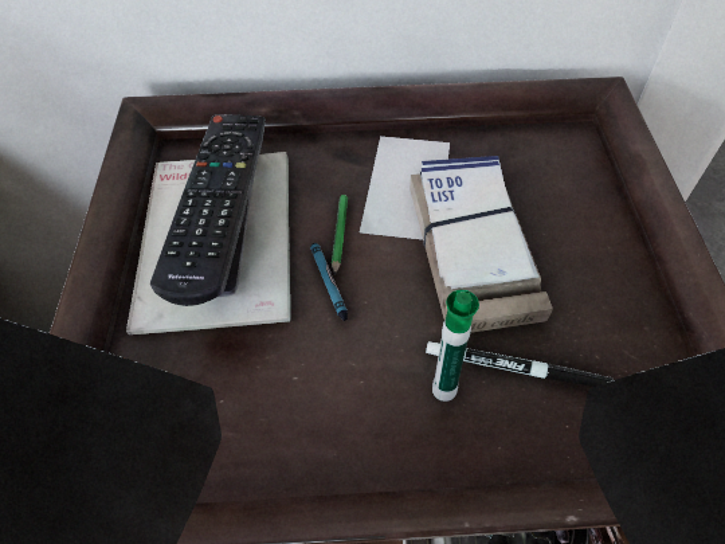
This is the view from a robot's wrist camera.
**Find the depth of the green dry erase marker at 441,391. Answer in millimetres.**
~382 millimetres

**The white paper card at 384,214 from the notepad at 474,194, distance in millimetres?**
~81 millimetres

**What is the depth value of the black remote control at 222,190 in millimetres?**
~455 millimetres

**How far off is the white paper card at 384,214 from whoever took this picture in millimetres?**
~502 millimetres

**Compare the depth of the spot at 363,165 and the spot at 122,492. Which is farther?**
the spot at 363,165

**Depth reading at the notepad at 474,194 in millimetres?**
~483 millimetres

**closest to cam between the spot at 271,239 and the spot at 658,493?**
the spot at 658,493

